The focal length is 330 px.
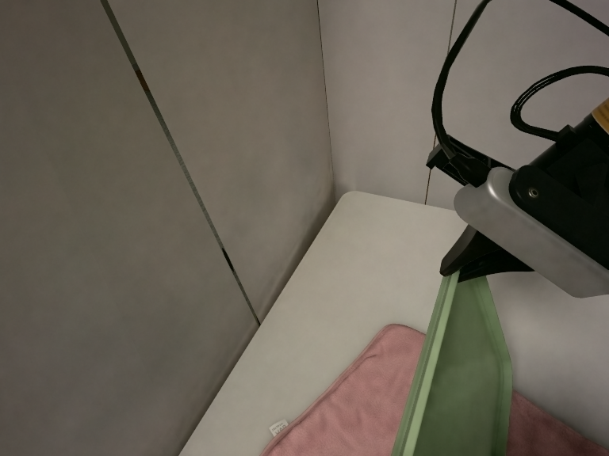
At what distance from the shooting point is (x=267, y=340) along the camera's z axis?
59.9cm

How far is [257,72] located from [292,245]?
1.168 ft

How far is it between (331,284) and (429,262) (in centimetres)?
20.0

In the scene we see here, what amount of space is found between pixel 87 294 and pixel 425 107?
61.9cm

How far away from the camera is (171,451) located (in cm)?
49.0

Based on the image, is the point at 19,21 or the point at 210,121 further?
the point at 210,121

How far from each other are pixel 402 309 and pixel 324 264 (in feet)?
0.594

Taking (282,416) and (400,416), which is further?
(282,416)

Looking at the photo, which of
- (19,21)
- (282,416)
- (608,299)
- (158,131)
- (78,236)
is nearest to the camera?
(19,21)

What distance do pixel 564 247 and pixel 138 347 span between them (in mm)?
408

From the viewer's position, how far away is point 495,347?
0.415m

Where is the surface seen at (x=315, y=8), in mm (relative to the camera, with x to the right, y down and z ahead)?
(21, -396, 603)

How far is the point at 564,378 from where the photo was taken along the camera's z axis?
49.0cm

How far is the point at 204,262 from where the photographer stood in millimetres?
455

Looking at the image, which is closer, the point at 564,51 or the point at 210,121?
the point at 210,121

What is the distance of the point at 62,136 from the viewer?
0.865ft

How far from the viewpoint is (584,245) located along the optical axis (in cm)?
14.6

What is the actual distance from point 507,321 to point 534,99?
0.373 m

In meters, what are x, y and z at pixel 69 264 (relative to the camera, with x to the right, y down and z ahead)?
(-0.206, 0.032, 0.292)

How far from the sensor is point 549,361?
51.0 centimetres

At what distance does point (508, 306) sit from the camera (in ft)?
1.902

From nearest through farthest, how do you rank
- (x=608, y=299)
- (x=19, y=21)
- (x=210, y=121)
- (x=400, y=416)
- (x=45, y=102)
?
(x=19, y=21), (x=45, y=102), (x=210, y=121), (x=400, y=416), (x=608, y=299)

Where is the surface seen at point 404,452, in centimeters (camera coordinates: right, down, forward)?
(5.9, 13.3, 19.8)
